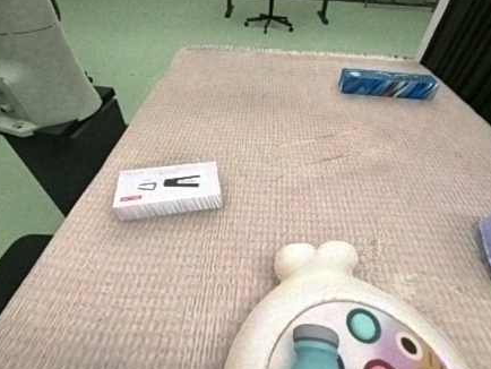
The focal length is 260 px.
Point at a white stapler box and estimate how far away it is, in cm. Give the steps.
Pixel: (183, 189)
Opposite edges: (115, 196), (218, 182)
Size in pixels = sqrt((218 - 115)^2 + (196 - 182)^2) = 104 px
Real size ≈ 12.5 cm
Depth = focal length * real size / size in pixels = 260 * 12.5 / 104 = 31.2 cm
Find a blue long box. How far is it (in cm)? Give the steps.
Pixel: (428, 86)
Opposite edges: (339, 80), (438, 88)
Size in pixels = sqrt((438 - 339)^2 + (88 - 80)^2) = 99 px
Real size ≈ 21.6 cm
Depth = focal length * real size / size in pixels = 260 * 21.6 / 99 = 56.7 cm
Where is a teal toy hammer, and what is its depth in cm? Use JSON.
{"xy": [317, 349], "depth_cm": 16.3}
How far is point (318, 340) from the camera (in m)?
0.167
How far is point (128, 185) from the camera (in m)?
0.328
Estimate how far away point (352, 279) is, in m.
0.239
